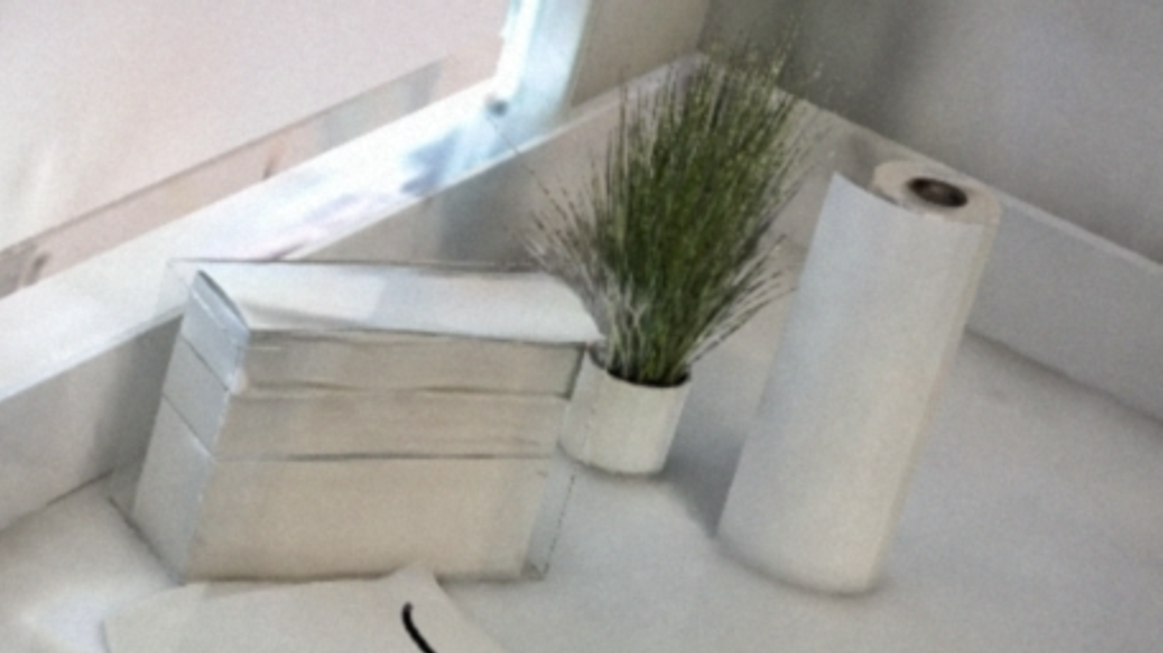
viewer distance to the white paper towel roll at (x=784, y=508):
3.5 m.
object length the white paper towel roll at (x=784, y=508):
0.3 m.
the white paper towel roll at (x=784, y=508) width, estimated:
0.1 m.
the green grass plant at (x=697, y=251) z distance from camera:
3.5 m.
